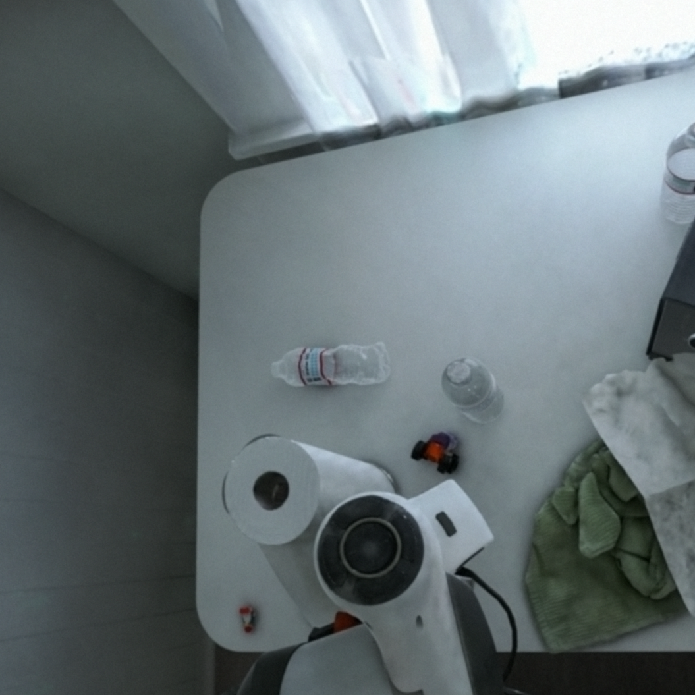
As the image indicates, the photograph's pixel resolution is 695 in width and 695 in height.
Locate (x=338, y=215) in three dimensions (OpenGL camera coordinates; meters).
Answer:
(-0.015, 0.216, -1.168)

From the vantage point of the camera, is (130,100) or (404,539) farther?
(130,100)

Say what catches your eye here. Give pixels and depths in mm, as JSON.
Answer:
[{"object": "standing water bottle", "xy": [489, 400], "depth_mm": 886}, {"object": "toy truck", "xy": [426, 451], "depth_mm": 962}]

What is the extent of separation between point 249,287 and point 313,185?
0.204 m

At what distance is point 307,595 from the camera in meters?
0.870

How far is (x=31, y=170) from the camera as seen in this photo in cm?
137.8

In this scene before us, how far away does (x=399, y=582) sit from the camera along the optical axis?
1.404 ft

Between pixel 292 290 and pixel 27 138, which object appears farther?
pixel 27 138

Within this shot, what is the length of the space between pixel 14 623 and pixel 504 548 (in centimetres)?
93.6

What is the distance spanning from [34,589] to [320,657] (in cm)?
110.6

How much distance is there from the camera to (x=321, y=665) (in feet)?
1.506

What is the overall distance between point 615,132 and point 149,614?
1.441 m

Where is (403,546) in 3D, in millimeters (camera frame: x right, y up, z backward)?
(35, -125, -437)

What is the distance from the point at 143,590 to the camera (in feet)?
5.481

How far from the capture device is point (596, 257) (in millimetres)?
1004

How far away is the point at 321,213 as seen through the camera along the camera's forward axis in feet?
3.875

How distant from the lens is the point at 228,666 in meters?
1.812

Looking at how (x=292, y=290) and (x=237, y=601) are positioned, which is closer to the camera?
(x=237, y=601)
